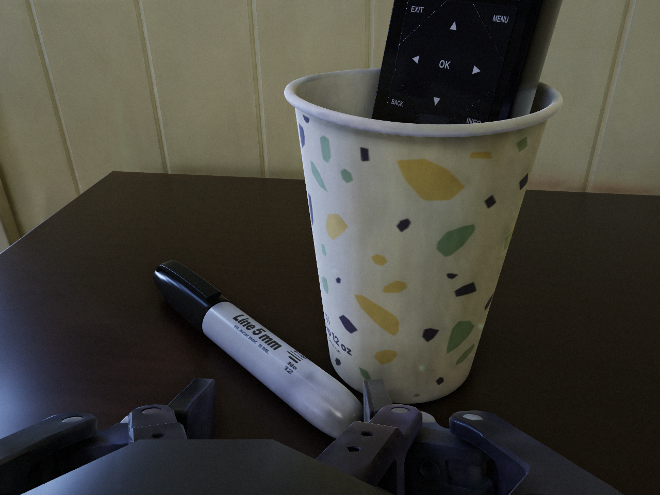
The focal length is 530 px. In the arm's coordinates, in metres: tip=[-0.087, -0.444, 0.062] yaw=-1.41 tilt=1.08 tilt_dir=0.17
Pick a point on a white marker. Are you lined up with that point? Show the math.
White marker: at (242, 346)
Going straight down, the gripper lands at: (290, 422)
Gap right in the image ≈ -0.020 m
Gap up in the image ≈ 0.025 m
Image right, in the arm's axes = (cos(yaw), sin(yaw)) = (cos(-1.41), sin(-1.41)) = (0.160, -0.987)
Image up, in the arm's axes = (-sin(yaw), cos(yaw)) = (0.987, 0.160)
Move = gap right × image right + gap up × image up = -0.020 × (0.160, -0.987) + 0.025 × (0.987, 0.160) = (0.021, 0.024) m
Goal = tip + move = (-0.087, -0.444) + (0.021, 0.024) = (-0.066, -0.420) m
Distance to move = √(0.021² + 0.024²) = 0.032 m
Lined up (within 0.02 m)? 0.032 ≥ 0.02, so no
